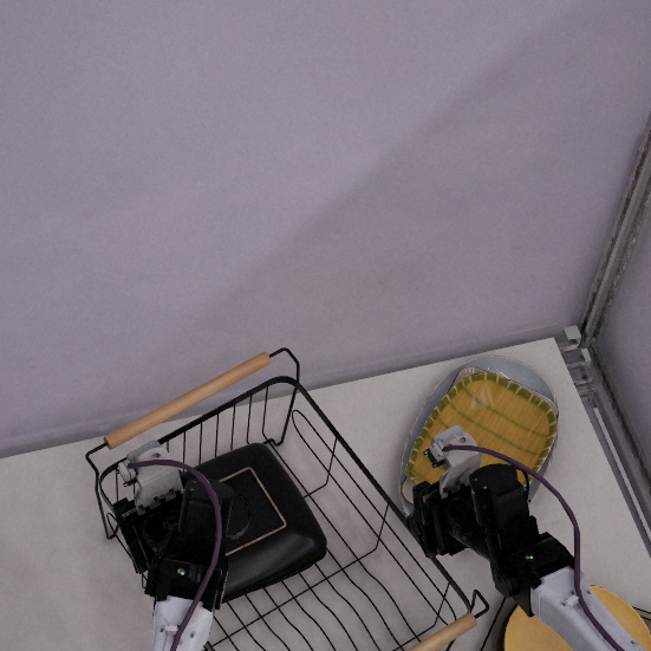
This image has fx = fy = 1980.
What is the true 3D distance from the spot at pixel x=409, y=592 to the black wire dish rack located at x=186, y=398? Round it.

Approximately 41 centimeters

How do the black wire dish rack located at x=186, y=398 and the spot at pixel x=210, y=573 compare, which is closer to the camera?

The spot at pixel x=210, y=573

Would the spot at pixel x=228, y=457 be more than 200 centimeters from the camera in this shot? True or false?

True

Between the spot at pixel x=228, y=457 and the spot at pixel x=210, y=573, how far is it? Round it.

Approximately 51 centimeters

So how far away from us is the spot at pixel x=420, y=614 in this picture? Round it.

Approximately 264 centimeters

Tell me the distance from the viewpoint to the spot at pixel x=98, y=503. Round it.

Approximately 256 centimeters

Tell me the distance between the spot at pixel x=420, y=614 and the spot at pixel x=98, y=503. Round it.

Approximately 45 centimeters

